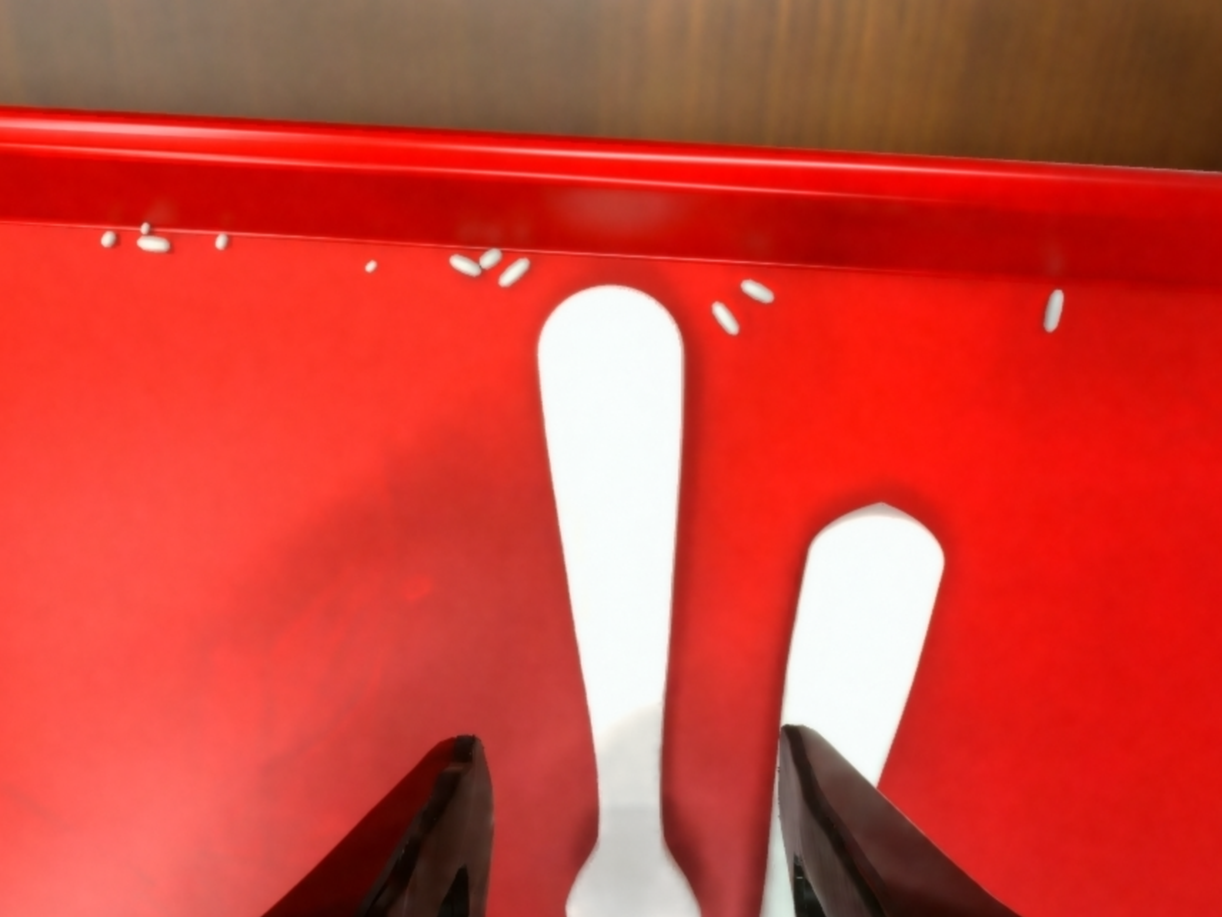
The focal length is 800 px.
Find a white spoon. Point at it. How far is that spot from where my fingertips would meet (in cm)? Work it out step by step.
Where the fingertips would meet: pixel (627, 782), depth ≈ 9.3 cm
White spoon: pixel (831, 690), depth ≈ 13.4 cm
Forward = object depth − fingertip depth = 13.4 − 9.3 = 4.1 cm
Right of the fingertips ≈ 3.6 cm
Down from the fingertips ≈ 0.3 cm
Distance = √(forward² + right² + down²) = √(4.1² + 3.6² + 0.3²) = 5.5 cm
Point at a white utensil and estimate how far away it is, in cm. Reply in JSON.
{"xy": [634, 506], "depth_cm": 12.7}
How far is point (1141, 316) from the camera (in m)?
0.12
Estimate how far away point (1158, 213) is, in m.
0.10
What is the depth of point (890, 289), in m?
0.12
